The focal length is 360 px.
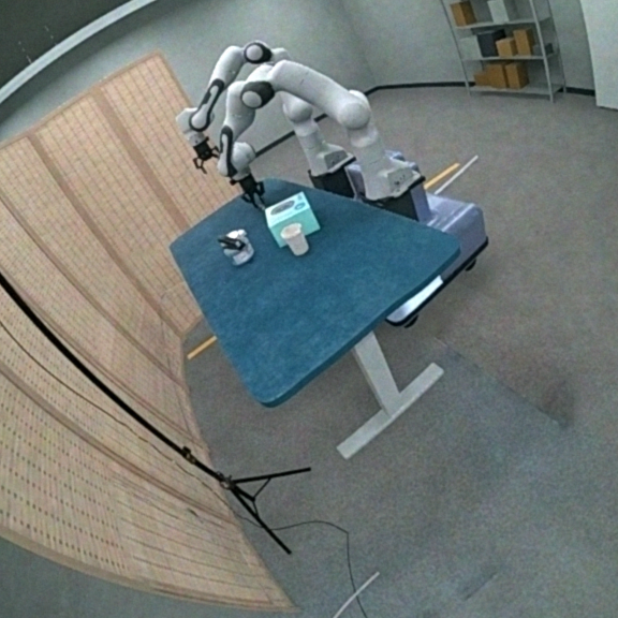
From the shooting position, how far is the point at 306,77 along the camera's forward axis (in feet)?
3.139

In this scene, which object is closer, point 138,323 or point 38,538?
point 38,538

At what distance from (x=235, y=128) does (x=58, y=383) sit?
3.486 feet

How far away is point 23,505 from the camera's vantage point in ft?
1.368

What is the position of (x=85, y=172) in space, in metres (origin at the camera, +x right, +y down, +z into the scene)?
(-1.286, -0.771, 1.651)

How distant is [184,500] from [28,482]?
2.228ft

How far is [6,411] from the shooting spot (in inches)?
21.50

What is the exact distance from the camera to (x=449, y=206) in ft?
5.409

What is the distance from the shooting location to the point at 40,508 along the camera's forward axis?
455 millimetres

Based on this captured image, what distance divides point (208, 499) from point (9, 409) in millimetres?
920

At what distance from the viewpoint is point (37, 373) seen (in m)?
0.764

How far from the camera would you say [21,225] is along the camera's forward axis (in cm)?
118.2

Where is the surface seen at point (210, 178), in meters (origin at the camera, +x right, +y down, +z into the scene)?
(-0.658, -0.869, 2.206)

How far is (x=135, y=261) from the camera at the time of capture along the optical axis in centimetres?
203.9

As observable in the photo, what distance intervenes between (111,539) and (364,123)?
1300 millimetres

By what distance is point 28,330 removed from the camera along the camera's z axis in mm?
852

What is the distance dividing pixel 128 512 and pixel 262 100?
4.146ft

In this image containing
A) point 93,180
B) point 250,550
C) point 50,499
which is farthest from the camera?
point 93,180

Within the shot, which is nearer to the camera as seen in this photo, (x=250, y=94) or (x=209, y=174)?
(x=250, y=94)

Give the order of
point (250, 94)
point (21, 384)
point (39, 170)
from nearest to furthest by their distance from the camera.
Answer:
point (21, 384) < point (250, 94) < point (39, 170)

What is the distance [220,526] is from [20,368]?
2.935 feet

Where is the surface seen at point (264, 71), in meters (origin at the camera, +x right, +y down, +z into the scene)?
(-0.148, -0.795, 1.000)

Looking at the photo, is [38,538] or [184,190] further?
[184,190]
